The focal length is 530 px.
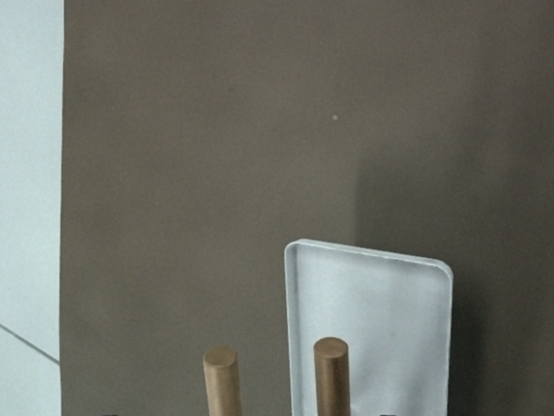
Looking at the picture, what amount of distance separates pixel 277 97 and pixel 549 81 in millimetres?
178

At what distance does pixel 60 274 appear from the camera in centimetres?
59.2

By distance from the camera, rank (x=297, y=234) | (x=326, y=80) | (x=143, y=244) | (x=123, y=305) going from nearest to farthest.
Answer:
(x=326, y=80), (x=297, y=234), (x=143, y=244), (x=123, y=305)

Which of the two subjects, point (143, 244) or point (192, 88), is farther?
point (143, 244)

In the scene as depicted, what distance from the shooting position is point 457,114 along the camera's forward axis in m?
0.344

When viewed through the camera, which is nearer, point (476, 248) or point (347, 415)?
point (347, 415)

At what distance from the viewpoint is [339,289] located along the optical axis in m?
0.352

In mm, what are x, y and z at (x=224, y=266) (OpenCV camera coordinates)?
(-47, 52, 474)

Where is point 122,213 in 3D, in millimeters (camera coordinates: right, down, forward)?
(-153, 5, 518)

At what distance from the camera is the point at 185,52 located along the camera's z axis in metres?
0.429

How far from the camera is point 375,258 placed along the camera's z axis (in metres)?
0.332

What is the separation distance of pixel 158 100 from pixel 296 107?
0.133 metres

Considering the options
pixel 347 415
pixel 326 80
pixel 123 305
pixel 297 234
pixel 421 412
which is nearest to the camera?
pixel 347 415

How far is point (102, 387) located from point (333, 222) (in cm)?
37.5

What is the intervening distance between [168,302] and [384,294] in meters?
0.257

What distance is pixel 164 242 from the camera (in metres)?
0.502

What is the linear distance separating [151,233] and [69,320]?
18.9cm

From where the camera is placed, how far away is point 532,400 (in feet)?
1.232

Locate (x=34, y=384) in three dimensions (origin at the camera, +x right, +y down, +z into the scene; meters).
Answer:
(-0.322, 0.234, 0.698)

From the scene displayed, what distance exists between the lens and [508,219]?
1.141 feet

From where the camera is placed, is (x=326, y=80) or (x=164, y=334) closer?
(x=326, y=80)

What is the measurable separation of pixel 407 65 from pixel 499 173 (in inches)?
3.54

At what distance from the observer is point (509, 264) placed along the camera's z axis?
356mm
